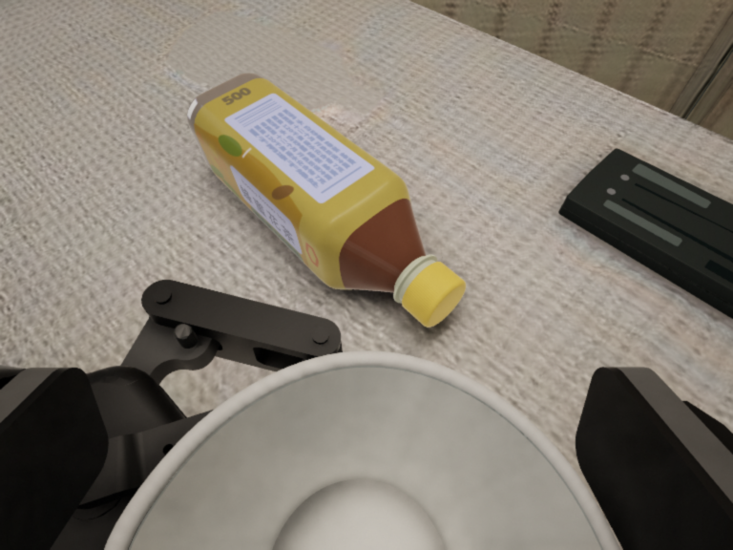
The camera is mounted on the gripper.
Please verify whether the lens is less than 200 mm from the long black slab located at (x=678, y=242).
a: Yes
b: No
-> b
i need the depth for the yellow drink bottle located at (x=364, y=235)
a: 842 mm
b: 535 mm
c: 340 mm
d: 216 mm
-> d
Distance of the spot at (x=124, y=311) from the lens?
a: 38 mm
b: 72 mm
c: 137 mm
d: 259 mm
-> d
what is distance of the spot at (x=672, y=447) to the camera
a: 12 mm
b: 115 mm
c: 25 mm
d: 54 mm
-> d
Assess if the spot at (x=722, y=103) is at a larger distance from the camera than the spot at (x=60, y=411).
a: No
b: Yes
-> b
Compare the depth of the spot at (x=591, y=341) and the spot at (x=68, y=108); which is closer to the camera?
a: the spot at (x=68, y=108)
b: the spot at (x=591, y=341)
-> b
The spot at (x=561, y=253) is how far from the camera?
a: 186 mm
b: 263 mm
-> b
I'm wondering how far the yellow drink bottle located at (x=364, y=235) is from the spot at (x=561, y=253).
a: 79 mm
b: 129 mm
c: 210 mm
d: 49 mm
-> b
